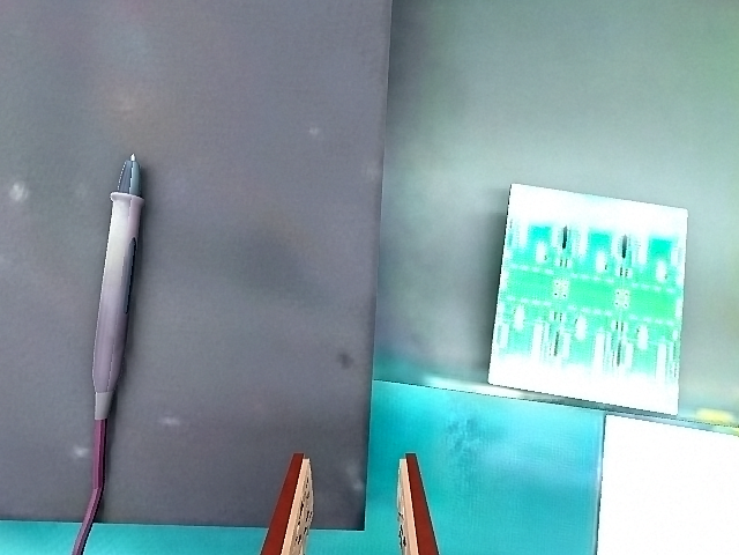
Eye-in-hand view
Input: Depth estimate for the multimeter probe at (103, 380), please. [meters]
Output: 0.141 m
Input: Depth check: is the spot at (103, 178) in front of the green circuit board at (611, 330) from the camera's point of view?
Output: yes
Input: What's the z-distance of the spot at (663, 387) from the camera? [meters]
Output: 0.205 m
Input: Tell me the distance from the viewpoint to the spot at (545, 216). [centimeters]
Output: 21.9 cm
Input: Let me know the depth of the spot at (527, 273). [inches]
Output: 8.5 in
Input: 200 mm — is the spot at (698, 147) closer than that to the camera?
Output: no
